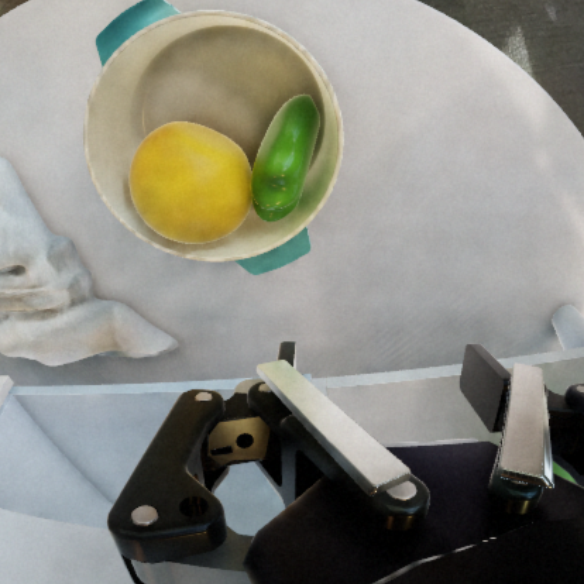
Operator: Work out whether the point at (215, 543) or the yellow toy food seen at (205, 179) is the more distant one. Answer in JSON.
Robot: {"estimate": "yellow toy food seen at (205, 179)"}
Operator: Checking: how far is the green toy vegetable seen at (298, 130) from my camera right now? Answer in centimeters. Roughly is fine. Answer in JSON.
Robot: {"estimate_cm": 19}
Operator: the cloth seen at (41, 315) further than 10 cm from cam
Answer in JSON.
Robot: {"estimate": true}
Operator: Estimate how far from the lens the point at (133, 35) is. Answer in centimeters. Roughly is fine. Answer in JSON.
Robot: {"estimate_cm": 15}
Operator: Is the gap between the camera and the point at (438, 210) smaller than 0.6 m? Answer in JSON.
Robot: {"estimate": true}
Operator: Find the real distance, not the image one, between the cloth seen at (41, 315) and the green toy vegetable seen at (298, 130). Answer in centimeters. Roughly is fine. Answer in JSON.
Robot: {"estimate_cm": 22}
